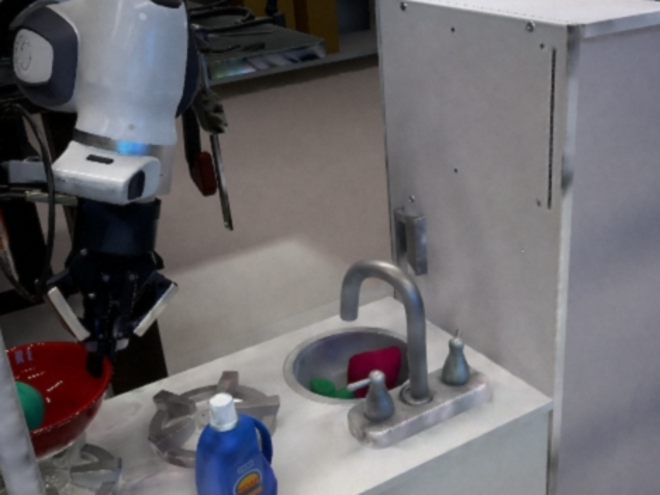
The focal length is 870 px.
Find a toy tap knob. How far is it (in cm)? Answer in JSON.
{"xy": [375, 398], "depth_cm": 85.3}
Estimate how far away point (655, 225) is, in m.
0.890
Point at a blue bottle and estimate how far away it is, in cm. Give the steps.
Location: (225, 464)
Opposite edges: (195, 476), (271, 467)
Apparent size = √((271 - 195)² + (476 - 467)²) = 77 px
Real size ≈ 6.7 cm
Depth = focal length · real size / apparent size = 870 · 6.7 / 77 = 75.7 cm
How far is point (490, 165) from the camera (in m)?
0.878
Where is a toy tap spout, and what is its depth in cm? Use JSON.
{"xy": [349, 284], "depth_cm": 87.5}
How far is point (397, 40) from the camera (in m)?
0.949
